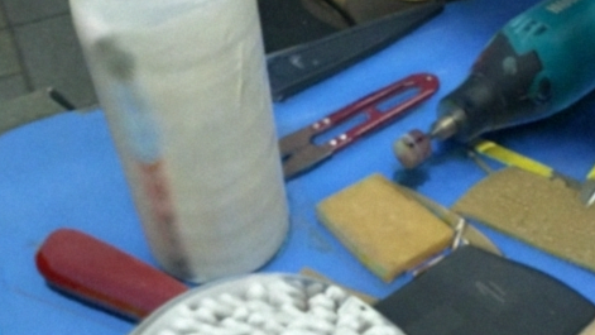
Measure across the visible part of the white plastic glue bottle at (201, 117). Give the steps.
Actual size ≈ 6.3 cm
Edge pixels: (110, 132), (272, 107)
Size in the image = √((272 - 110)² + (132 - 107)²) = 164 px
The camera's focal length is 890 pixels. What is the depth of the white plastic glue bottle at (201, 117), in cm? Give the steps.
Distance = focal length · actual size / size in the image = 890 · 6.3 / 164 = 34.2 cm
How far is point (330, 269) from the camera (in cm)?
38.8
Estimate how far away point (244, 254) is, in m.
0.38
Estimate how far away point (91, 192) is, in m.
0.43
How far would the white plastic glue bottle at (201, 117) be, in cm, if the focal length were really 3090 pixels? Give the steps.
Distance = focal length · actual size / size in the image = 3090 · 6.3 / 164 = 118.7 cm
